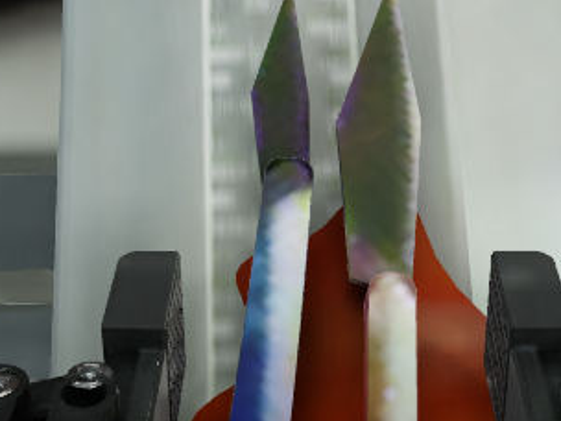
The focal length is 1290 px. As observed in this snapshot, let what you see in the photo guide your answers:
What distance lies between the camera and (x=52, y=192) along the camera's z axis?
3.254 ft

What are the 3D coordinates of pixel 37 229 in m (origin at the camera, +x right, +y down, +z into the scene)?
(-0.184, 0.015, 0.982)

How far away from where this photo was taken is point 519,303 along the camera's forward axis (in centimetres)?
15.6

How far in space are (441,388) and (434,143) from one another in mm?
43

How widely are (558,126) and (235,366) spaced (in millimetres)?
63

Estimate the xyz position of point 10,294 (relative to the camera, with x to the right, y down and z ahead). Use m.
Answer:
(-0.161, 0.050, 0.774)

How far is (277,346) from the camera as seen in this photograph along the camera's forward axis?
0.560ft

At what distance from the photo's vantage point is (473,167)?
198 millimetres

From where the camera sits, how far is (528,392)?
0.146 m

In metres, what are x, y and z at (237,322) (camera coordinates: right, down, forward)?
(-0.006, 0.016, 0.190)

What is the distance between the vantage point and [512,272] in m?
0.163

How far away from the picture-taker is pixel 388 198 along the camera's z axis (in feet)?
0.592

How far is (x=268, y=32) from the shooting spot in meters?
0.207

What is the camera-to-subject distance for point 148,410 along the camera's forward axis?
5.67 inches
